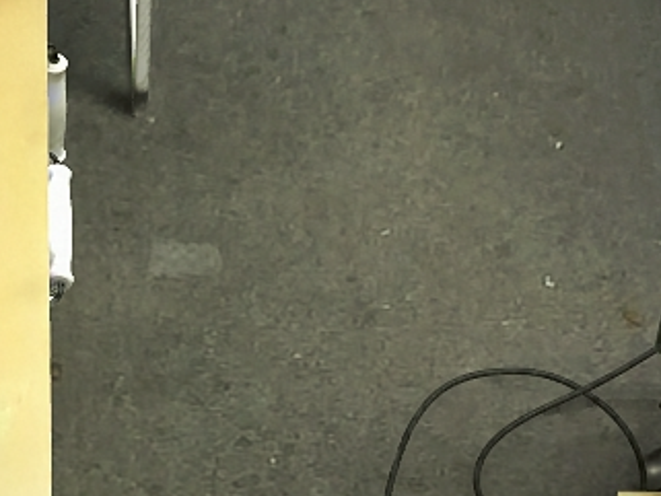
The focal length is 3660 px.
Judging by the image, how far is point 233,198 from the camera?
11.332ft

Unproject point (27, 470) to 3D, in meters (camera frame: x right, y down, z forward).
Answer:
(-0.169, 0.124, 2.049)

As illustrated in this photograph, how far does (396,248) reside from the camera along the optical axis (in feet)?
11.224

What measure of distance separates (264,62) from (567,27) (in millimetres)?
309

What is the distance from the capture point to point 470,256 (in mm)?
3419

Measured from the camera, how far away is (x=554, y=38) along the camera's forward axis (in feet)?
11.919

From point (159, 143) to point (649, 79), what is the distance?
0.492m

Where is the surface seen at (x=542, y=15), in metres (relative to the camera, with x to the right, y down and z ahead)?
(0.212, -0.233, 3.655)

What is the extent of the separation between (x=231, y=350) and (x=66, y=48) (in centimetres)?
42.6

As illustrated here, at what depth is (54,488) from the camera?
10.490ft

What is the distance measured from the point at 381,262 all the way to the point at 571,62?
340mm

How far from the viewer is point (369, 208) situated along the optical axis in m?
3.455

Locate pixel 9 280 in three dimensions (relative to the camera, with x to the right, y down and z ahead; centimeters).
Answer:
(-18.9, 1.9, 214.8)

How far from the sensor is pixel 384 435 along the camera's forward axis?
3261 millimetres

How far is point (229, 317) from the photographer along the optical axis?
3348mm

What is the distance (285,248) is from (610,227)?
310mm

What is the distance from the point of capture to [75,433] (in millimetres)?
3243
